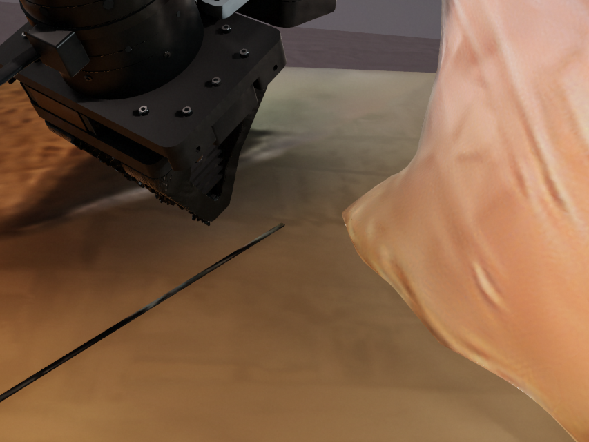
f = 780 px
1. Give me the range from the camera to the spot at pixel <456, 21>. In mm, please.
421 mm
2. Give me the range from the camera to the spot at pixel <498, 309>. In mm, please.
345 mm
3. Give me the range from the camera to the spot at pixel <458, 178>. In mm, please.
376 mm
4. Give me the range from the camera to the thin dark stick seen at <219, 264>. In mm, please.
409 mm
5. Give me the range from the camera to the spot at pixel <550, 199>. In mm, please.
324 mm
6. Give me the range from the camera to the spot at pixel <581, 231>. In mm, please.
321 mm
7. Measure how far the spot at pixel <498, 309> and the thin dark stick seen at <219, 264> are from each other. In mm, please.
146 mm
